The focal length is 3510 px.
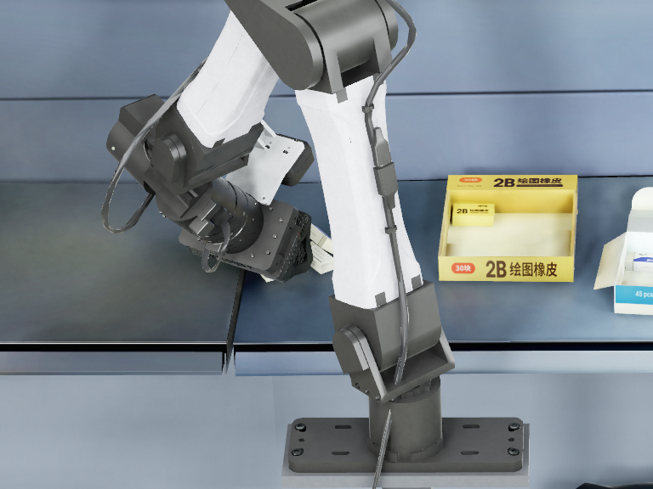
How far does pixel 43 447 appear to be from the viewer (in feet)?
11.91

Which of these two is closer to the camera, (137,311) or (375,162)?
(375,162)

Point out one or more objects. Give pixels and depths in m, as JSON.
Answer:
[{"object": "yellow eraser", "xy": [462, 210], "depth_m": 3.350}, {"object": "yellow display box", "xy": [540, 243], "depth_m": 3.317}]

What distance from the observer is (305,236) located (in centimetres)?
322.0

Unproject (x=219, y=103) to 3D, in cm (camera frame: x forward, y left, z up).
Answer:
(300.1, 9.1, 12.1)

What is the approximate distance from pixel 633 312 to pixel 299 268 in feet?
1.02

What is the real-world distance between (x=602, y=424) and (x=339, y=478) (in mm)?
652

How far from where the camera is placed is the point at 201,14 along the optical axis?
3.36 m

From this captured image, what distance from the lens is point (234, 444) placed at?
11.849 ft

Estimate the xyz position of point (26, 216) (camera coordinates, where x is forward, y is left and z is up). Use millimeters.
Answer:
(3406, 290, 27)

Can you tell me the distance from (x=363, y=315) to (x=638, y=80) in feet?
1.84

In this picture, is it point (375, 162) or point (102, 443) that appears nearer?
point (375, 162)

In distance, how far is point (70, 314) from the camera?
324.9 centimetres

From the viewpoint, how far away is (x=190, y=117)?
9.948 feet

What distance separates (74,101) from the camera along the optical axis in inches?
134.46

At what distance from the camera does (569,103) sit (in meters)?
3.39

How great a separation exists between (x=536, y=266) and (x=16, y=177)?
1.807ft

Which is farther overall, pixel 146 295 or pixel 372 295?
pixel 146 295
